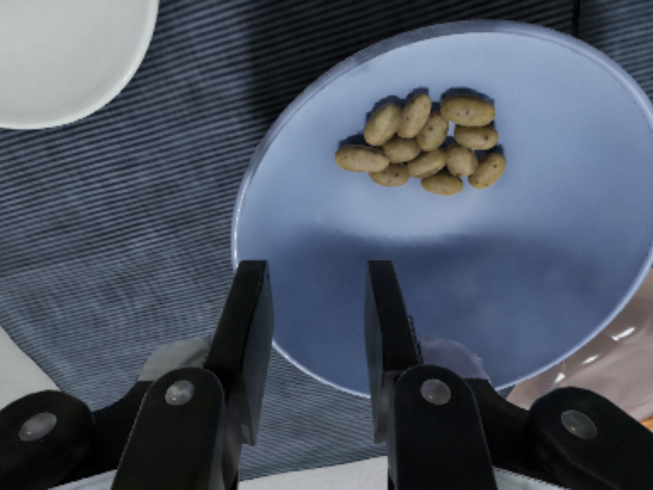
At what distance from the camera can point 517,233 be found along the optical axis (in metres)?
0.202

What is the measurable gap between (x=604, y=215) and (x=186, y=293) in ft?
0.697

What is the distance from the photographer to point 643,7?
0.562ft

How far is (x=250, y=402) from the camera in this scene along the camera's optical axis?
0.076 metres

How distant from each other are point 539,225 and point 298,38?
13.7cm

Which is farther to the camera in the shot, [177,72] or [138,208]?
[138,208]

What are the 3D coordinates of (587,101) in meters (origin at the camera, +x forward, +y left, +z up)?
(0.142, -0.089, 0.049)

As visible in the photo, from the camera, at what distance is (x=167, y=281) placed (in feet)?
0.787

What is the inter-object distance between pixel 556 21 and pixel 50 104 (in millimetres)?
217

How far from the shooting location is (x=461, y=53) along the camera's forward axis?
148 millimetres

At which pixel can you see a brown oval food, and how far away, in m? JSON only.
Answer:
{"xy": [383, 130], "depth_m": 0.178}

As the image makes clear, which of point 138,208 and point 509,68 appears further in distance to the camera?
point 138,208

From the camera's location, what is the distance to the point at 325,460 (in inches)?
13.01

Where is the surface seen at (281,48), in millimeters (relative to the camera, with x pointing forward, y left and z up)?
(178, 19, 84)

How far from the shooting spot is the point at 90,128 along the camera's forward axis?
0.195 meters

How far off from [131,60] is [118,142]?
4.5cm

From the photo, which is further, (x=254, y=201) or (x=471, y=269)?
(x=471, y=269)

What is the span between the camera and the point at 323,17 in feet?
0.565
